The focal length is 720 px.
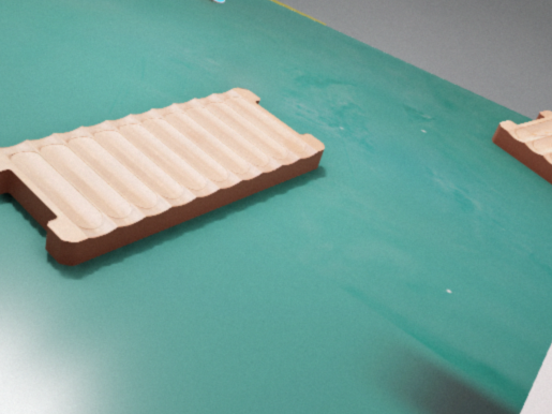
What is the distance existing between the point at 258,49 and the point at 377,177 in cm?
16.0

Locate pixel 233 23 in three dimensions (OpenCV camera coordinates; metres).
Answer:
(-0.034, -0.144, 0.566)

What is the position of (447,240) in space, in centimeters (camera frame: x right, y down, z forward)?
(9.6, 1.9, 40.4)

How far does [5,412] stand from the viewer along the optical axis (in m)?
0.251

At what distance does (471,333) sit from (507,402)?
0.133ft

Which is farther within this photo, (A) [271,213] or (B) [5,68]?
(B) [5,68]

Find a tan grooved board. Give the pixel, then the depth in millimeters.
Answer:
(114, 166), 357 millimeters

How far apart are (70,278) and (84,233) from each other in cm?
2.0

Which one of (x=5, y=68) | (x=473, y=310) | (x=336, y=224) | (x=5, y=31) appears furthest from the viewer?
(x=5, y=31)

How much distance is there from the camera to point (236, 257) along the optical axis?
346 millimetres

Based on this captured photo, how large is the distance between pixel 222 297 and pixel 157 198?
0.060 m

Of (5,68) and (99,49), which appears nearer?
(5,68)

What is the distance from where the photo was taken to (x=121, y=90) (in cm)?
44.1

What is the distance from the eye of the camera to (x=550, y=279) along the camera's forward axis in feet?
1.314

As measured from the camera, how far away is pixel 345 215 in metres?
0.398

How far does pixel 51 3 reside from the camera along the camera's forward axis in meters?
0.510

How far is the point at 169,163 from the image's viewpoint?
37.3 cm

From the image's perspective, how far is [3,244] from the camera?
1.030 feet
